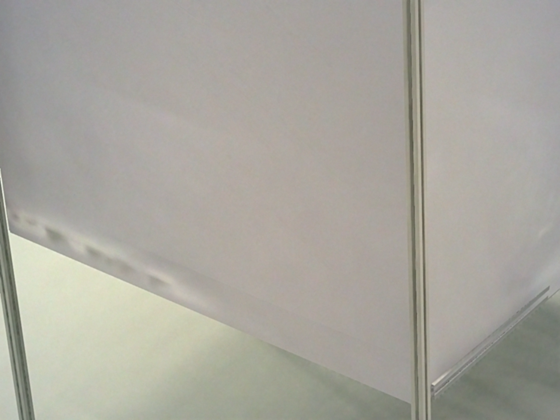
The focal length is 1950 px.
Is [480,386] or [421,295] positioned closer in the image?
[421,295]

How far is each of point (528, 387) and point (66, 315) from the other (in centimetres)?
136.4

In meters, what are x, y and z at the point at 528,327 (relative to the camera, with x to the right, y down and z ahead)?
(0.702, 0.332, 5.493)

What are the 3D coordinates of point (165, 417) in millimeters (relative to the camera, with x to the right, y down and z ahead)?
(-307, 556, 5222)

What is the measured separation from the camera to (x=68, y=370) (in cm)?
542.2

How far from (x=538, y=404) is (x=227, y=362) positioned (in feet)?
2.864

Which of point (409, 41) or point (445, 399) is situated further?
point (445, 399)

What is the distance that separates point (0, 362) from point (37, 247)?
597mm

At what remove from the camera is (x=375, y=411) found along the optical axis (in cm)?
520.1

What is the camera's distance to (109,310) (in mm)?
5663

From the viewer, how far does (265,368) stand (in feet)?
17.679

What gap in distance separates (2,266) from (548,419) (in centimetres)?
149.4

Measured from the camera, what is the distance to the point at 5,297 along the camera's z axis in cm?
484.7

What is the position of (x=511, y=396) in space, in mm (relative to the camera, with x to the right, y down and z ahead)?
(623, 500, 5228)

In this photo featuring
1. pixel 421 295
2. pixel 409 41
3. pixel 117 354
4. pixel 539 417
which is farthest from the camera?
pixel 117 354

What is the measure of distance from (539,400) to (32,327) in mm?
1476

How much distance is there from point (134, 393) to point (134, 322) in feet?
1.112

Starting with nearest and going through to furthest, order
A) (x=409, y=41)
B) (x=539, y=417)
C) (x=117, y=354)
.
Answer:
1. (x=409, y=41)
2. (x=539, y=417)
3. (x=117, y=354)

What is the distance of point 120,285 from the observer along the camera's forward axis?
5.775 meters

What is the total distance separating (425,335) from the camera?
395.1 centimetres

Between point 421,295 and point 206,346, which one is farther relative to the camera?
point 206,346

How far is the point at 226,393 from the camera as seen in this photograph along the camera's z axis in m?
5.297

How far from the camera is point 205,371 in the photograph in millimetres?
5388
